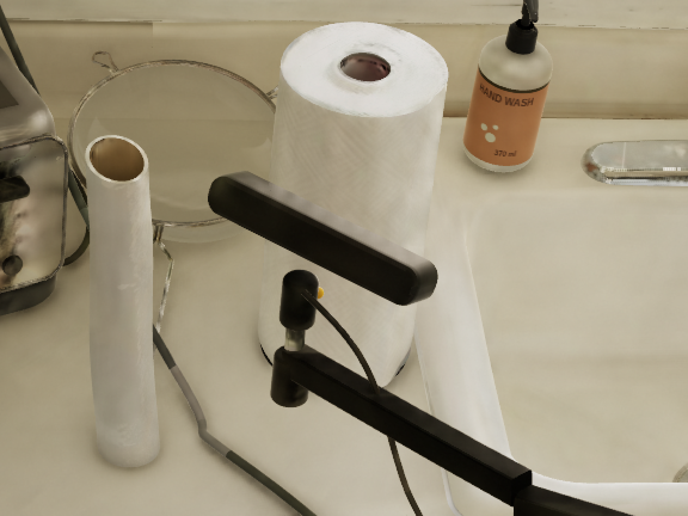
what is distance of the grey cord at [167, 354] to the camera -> The distance between the camera and the grey cord at [167, 354] comes out to 2.31 m.
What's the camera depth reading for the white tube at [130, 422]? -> The range from the camera to the white tube at [130, 422] is 2.22 m.
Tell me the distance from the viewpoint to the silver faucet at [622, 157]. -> The silver faucet at [622, 157] has a depth from the camera of 2.62 m.
